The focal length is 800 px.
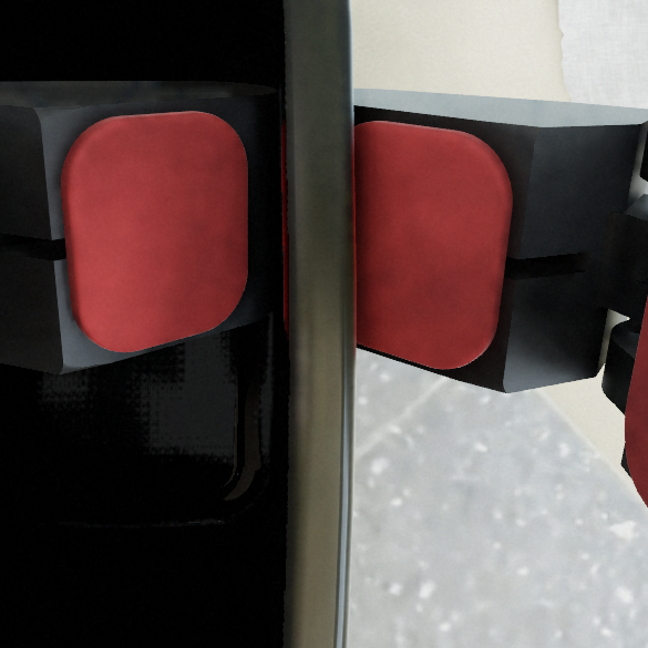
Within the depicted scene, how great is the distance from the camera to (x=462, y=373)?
118 mm

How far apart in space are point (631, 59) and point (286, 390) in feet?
1.130

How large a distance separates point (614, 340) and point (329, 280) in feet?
0.141

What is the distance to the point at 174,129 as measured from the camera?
0.371 feet

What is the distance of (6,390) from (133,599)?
4.54 inches

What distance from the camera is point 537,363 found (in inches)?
4.56

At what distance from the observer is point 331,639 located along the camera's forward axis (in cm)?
11.4

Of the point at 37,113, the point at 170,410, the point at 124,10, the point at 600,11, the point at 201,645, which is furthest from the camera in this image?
the point at 600,11

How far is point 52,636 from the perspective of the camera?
0.257 metres

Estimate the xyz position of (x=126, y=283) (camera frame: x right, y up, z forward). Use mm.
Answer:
(-28, 6, 115)

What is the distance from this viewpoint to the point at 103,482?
34.5cm

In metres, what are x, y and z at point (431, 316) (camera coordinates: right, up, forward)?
(0.016, 0.001, 0.116)

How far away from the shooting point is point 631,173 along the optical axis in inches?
4.34

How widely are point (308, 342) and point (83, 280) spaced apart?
3.2 centimetres

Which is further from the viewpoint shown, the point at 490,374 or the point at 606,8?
the point at 606,8

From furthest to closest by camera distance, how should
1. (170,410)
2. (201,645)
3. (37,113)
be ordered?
(170,410), (201,645), (37,113)

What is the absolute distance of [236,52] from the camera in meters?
0.209

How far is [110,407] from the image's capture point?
34.3 centimetres

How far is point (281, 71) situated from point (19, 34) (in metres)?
0.150

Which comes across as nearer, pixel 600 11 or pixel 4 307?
pixel 4 307

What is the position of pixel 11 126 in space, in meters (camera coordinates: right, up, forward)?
(-0.041, 0.026, 0.104)

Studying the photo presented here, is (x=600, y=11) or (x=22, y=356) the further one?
(x=600, y=11)
